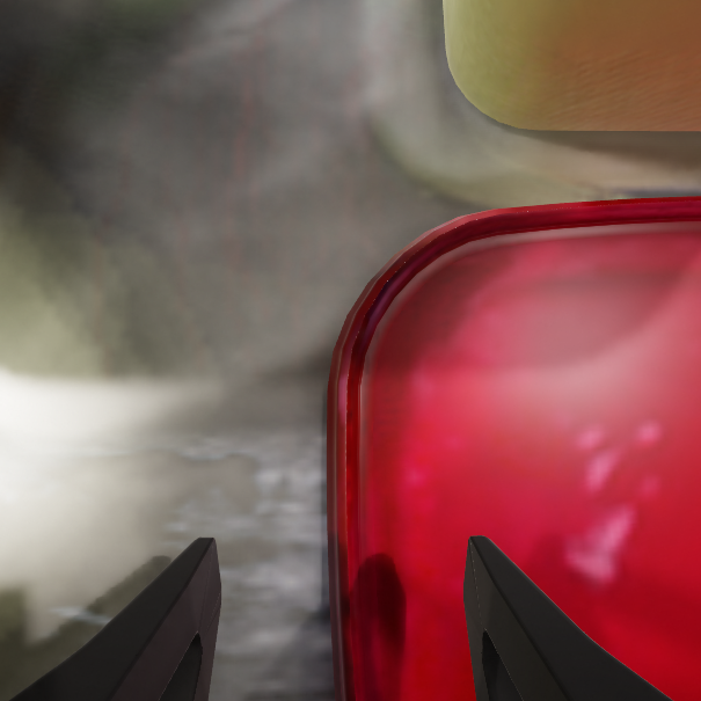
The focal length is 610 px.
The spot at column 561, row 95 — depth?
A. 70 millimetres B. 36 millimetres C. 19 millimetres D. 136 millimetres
D

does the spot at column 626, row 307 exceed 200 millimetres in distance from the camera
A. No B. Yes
A

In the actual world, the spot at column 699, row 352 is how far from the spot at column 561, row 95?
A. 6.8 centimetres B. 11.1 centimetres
A

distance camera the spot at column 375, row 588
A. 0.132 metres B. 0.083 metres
A

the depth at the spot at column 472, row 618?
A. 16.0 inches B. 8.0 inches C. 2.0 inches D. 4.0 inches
D

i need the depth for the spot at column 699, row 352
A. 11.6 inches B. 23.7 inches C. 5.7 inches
C

